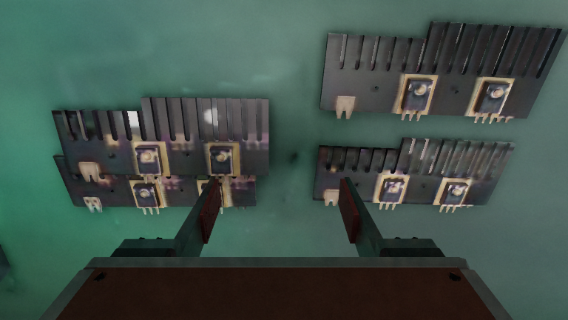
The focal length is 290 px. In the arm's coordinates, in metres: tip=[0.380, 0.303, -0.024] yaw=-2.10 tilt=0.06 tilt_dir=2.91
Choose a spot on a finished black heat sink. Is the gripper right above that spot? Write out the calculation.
Finished black heat sink: pixel (433, 67)
Going straight down, the gripper lands at: (279, 168)
Offset right in the image ≈ 0.106 m
Offset up in the image ≈ 0.079 m
Image right, in the arm's axes = (cos(yaw), sin(yaw)) = (cos(-2.10), sin(-2.10)) = (-0.505, -0.863)
Image up, in the arm's axes = (-sin(yaw), cos(yaw)) = (0.863, -0.505)
Move = offset right · image right + offset up · image up = 0.106 · (-0.505, -0.863) + 0.079 · (0.863, -0.505) = (0.015, -0.131) m
New position = tip + move = (0.380, 0.303) + (0.015, -0.131) = (0.395, 0.172) m
Length of the move = √(0.015² + (-0.131)²) = 0.132 m
Lined up (within 0.02 m)? 0.132 ≥ 0.02, so no
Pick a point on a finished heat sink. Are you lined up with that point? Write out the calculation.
Finished heat sink: pixel (234, 136)
Going straight down, the gripper lands at: (279, 168)
Offset right in the image ≈ -0.033 m
Offset up in the image ≈ 0.031 m
Image right, in the arm's axes = (cos(yaw), sin(yaw)) = (cos(-2.10), sin(-2.10)) = (-0.505, -0.863)
Image up, in the arm's axes = (-sin(yaw), cos(yaw)) = (0.863, -0.505)
Move = offset right · image right + offset up · image up = -0.033 · (-0.505, -0.863) + 0.031 · (0.863, -0.505) = (0.043, 0.013) m
New position = tip + move = (0.380, 0.303) + (0.043, 0.013) = (0.423, 0.316) m
Length of the move = √(0.043² + 0.013²) = 0.045 m
Lined up (within 0.02 m)? 0.045 ≥ 0.02, so no
